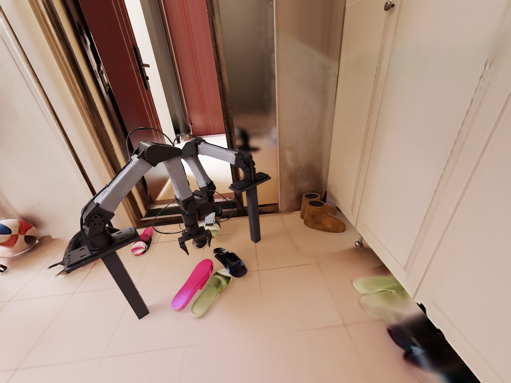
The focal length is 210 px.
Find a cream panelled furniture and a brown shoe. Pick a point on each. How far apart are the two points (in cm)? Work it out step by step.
Cream panelled furniture: pixel (349, 138), depth ≈ 102.5 cm
Brown shoe: pixel (312, 218), depth ≈ 124.0 cm
Offset across the image ≈ 44.2 cm
Depth offset = 124.0 − 102.5 = 21.5 cm
Total distance = √(offset across the image² + depth offset²) = √(44.2² + 21.5²) = 49.2 cm
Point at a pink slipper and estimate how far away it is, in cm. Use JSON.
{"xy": [193, 282], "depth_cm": 92.5}
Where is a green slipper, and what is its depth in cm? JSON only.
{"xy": [218, 279], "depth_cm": 94.3}
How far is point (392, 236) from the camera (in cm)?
79.4
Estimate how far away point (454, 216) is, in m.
0.545
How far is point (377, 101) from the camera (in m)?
0.788
